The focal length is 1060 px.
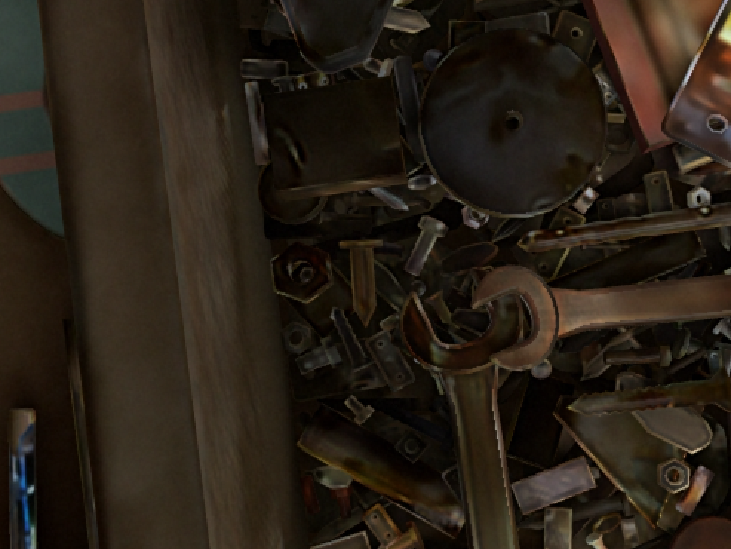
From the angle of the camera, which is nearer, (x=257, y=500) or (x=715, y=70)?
(x=257, y=500)

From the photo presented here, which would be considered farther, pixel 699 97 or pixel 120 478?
pixel 699 97

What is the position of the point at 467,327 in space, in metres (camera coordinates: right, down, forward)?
(0.025, 0.013, 0.259)

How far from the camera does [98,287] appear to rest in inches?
6.95

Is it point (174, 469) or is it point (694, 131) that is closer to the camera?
point (174, 469)

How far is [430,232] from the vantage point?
0.857 ft

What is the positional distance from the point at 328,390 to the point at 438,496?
0.038m

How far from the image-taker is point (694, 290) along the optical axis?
0.792 feet

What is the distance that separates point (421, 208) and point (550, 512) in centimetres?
8.2

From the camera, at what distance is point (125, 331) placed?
175mm

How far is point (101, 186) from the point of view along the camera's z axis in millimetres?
178

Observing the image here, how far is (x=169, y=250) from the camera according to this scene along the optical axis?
0.578ft

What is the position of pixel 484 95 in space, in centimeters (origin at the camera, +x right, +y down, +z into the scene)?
(2.8, -4.3, 25.2)

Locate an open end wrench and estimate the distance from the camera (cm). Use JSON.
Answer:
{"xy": [490, 511], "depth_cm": 24.7}

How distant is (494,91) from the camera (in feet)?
0.828

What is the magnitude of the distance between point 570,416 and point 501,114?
2.93 inches

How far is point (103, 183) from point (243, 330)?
5.8 cm

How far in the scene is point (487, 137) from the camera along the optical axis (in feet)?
0.825
